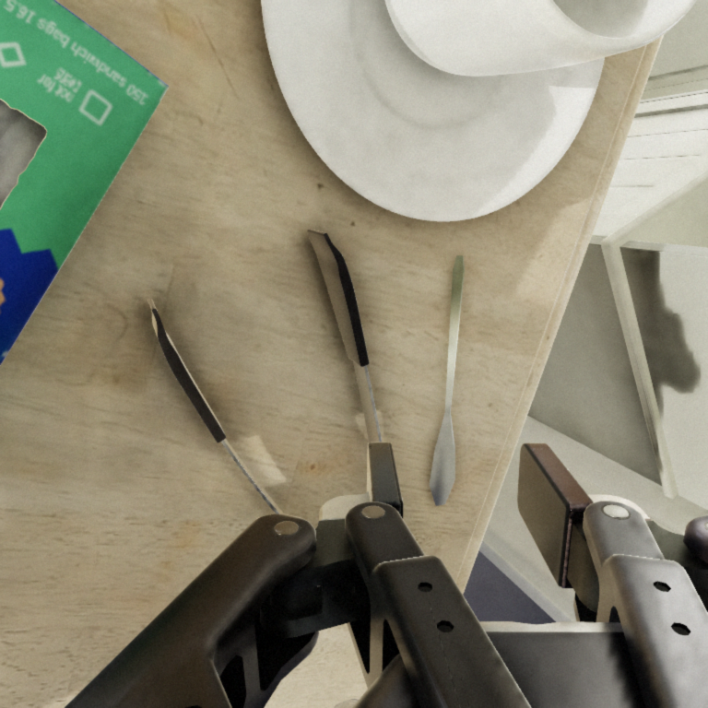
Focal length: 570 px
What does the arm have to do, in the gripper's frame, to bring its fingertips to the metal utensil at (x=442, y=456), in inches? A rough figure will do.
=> Right: 1 in; down: 3 in; forward: 7 in.
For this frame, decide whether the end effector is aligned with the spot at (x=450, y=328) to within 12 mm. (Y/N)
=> N.
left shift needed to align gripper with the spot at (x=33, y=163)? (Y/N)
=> Y.
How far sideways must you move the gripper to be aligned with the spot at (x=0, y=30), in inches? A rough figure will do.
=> Left: 5 in.
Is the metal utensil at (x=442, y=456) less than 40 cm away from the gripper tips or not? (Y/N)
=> Y.
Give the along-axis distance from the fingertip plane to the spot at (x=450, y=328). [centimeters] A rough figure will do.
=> About 17 cm.
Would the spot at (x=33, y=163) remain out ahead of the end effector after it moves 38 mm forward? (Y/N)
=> N.
